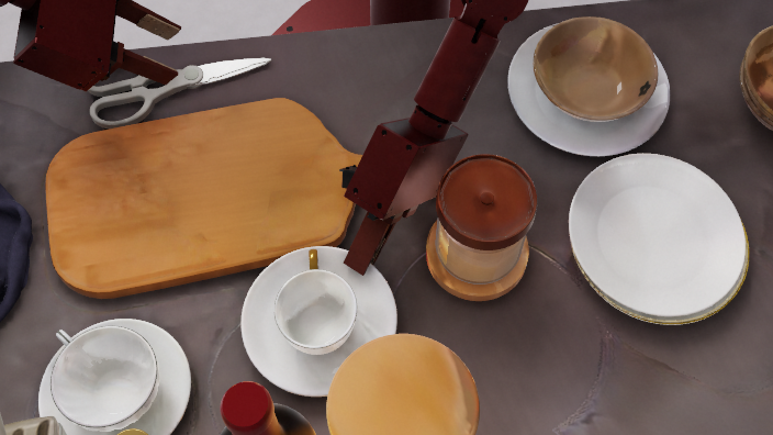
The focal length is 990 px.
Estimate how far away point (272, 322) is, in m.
0.937
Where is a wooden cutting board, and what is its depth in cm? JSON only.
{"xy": [119, 237], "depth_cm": 96.7}
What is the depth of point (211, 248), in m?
0.965
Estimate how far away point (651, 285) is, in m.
0.962
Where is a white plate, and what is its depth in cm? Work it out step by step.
Location: (633, 220)
Edges: (593, 170), (721, 299)
Apparent size = √((721 - 593)² + (299 - 170)²) = 182 px
Physical size ≈ 17.7 cm
Distance = focal length × physical size / apparent size = 990 × 17.7 / 182 = 96.3 cm
